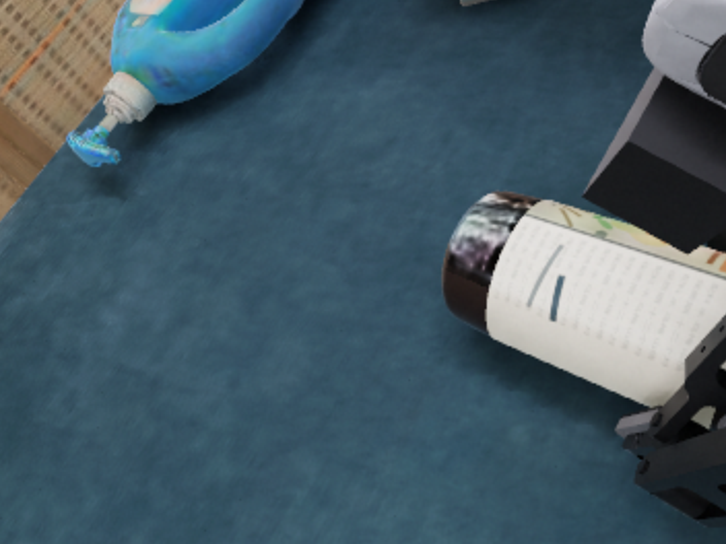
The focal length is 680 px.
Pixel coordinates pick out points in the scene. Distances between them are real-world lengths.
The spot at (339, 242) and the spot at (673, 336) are 20.7 cm apart.
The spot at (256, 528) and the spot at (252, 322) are 11.7 cm apart.
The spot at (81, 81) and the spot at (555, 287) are 74.8 cm apart.
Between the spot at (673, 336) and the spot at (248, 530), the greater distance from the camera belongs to the spot at (248, 530).
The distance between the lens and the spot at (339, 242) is 40.4 cm.
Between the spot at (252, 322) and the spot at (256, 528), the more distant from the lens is the spot at (252, 322).
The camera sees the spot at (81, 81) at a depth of 83.7 cm.
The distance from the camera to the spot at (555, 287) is 27.0 cm.
